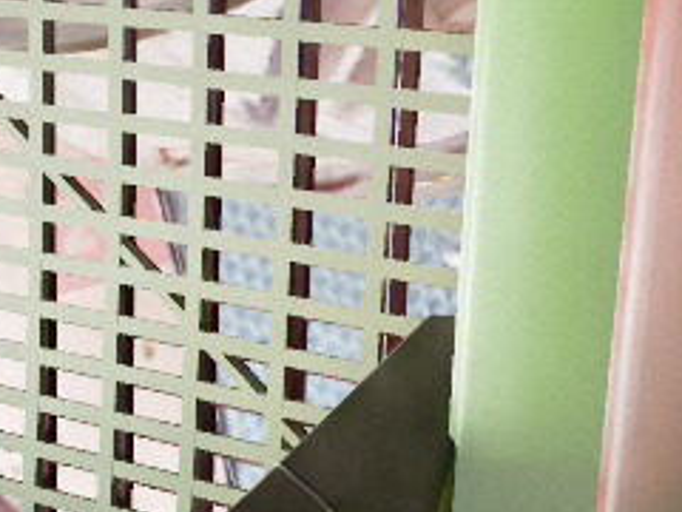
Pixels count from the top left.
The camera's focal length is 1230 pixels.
Q1. camera to pixel column 487, row 490 distance pls
Give it in metres.
A1. 0.079

Q2. camera to pixel column 581, row 484 distance pls
Give it in metres.
A2. 0.076

Q3. camera to pixel column 515, row 120 distance pls
Give it in metres.
A3. 0.075

Q4. camera to pixel column 154, row 450 distance pls
Give it in metres.
A4. 0.737

Q5. camera to pixel column 618, row 226 distance pls
Give it in metres.
A5. 0.073

Q6. camera to pixel column 345, row 177 distance pls
Give it in metres.
A6. 0.285

Q7. Estimate the camera's range to pixel column 157, row 283. Give it in metres.
A7. 0.194

Q8. Between pixel column 157, row 283 and pixel column 487, row 490, what's the distance? Give it in metres.
A8. 0.121

